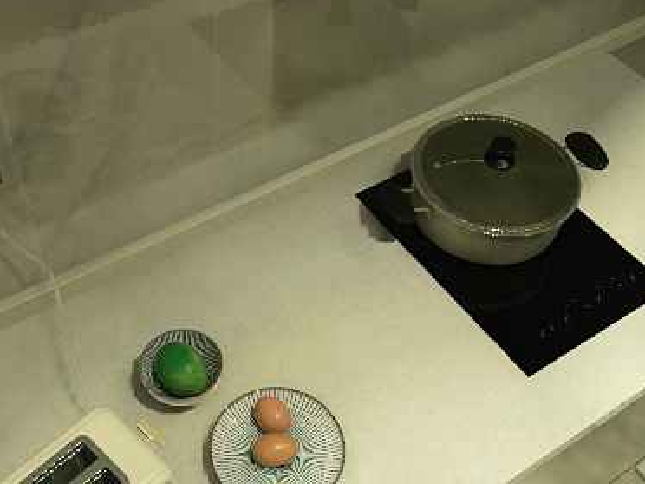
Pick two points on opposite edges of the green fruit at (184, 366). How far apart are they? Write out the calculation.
Physical size ≈ 5.9 cm
Edge pixels: (166, 385), (197, 354)
Size in the image = sqrt((197 - 166)^2 + (385 - 354)^2) = 44 px
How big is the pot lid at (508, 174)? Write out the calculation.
Physical size ≈ 26.0 cm
Edge pixels: (416, 174), (576, 174)
Size in the image = 576 - 416 = 160 px
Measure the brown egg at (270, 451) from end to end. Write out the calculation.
Physical size ≈ 5.7 cm
Edge pixels: (255, 459), (294, 439)
Size in the image = sqrt((294 - 255)^2 + (459 - 439)^2) = 44 px
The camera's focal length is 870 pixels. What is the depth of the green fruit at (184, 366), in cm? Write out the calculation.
Depth = focal length * physical size / size in the image = 870 * 5.9 / 44 = 116.7 cm
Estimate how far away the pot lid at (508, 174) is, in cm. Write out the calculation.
Depth = focal length * physical size / size in the image = 870 * 26.0 / 160 = 141.4 cm
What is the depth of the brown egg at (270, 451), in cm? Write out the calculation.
Depth = focal length * physical size / size in the image = 870 * 5.7 / 44 = 112.7 cm
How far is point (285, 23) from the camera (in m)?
1.22
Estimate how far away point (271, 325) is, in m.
1.31
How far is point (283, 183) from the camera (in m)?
1.45
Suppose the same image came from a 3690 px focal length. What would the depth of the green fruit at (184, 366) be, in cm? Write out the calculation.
Depth = focal length * physical size / size in the image = 3690 * 5.9 / 44 = 494.8 cm
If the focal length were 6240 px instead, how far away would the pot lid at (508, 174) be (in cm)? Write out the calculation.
Depth = focal length * physical size / size in the image = 6240 * 26.0 / 160 = 1014.0 cm
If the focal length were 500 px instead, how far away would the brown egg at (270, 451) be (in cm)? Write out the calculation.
Depth = focal length * physical size / size in the image = 500 * 5.7 / 44 = 64.8 cm
